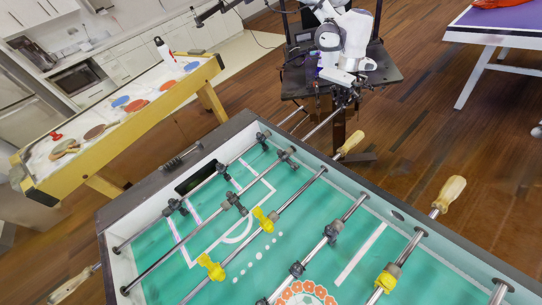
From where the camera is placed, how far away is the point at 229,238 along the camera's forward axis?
0.68 m

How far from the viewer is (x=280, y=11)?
0.73 m

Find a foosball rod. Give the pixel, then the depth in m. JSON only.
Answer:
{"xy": [392, 274], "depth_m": 0.441}

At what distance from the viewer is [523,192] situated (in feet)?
3.97

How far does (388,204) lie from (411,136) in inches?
56.56

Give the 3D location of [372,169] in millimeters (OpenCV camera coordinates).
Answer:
(780, 129, 1551)

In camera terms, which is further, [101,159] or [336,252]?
[101,159]

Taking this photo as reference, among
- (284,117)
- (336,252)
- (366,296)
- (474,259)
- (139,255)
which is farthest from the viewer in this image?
(284,117)

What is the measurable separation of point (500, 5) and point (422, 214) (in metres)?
1.55

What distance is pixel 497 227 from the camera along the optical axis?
1.13 meters

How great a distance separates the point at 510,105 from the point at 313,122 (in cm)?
156.1

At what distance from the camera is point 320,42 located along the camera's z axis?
0.70 m

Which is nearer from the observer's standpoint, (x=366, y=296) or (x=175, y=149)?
(x=366, y=296)

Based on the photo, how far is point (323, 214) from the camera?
0.66 meters

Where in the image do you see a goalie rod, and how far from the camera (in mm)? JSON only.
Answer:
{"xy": [265, 134], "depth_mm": 842}

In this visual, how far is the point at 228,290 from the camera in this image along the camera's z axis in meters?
0.58

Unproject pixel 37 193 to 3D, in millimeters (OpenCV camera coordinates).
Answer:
(-1306, 230, 1125)

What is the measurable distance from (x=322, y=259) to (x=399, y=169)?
48.76 inches

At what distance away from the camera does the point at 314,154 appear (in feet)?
2.25
